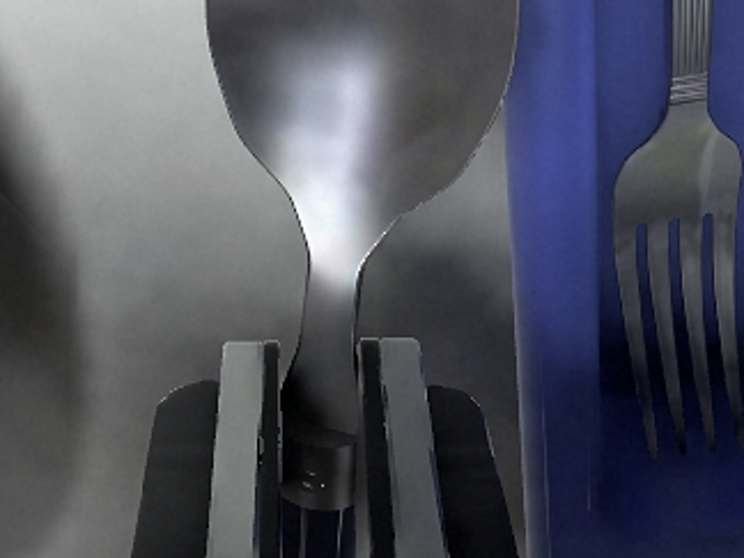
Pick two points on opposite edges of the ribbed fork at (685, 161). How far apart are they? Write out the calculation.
Real span: about 2.4 cm
Edges: (622, 162), (741, 161)
Span in the image = sqrt((741 - 622)^2 + (162 - 161)^2) = 119 px
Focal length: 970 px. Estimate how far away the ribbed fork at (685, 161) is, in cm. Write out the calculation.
Distance = focal length * real span / span in the image = 970 * 2.4 / 119 = 19.6 cm
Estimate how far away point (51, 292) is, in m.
0.220
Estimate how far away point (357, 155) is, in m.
0.102
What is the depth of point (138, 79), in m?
0.193
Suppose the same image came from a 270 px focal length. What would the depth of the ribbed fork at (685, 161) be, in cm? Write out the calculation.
Distance = focal length * real span / span in the image = 270 * 2.4 / 119 = 5.4 cm
